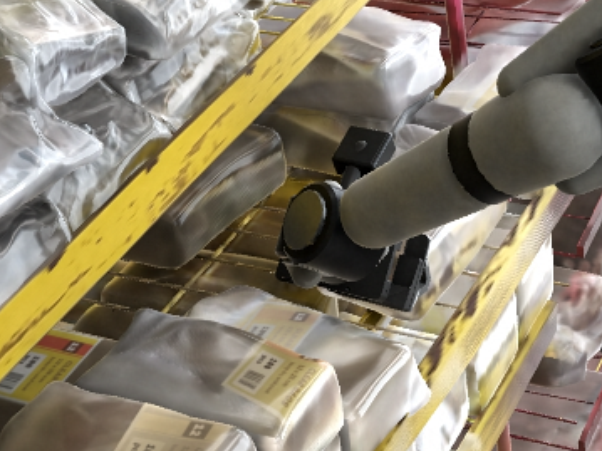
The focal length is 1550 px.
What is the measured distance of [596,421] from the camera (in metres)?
2.07

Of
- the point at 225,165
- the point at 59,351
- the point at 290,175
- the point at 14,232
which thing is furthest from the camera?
the point at 290,175

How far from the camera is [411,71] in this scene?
1582mm

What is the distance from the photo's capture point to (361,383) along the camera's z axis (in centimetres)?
124.5

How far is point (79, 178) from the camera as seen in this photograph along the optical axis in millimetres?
1051

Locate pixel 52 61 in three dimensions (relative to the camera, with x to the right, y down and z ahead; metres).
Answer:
(-0.163, -0.108, 1.018)

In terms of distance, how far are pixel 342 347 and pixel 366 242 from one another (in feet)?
0.61

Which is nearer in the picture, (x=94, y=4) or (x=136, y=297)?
(x=94, y=4)

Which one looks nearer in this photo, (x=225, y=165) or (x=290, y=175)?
(x=225, y=165)

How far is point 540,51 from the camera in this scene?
993 mm

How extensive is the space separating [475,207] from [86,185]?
0.27 meters

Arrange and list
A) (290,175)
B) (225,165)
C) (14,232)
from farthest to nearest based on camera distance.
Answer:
1. (290,175)
2. (225,165)
3. (14,232)

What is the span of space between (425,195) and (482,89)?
1.854 ft

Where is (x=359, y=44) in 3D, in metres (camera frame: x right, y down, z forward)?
(0.059, -0.182, 1.560)

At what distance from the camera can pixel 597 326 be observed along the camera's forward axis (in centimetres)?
211.3

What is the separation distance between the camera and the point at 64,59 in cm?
103.5

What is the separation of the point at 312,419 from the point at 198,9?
1.032ft

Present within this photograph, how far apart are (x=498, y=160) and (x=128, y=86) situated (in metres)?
0.29

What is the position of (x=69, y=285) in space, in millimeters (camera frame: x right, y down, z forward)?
(-155, 40, 1036)

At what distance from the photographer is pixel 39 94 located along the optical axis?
101.0cm

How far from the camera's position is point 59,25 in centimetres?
104.1

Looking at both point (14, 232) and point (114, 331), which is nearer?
point (14, 232)

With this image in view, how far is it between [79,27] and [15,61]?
0.261ft
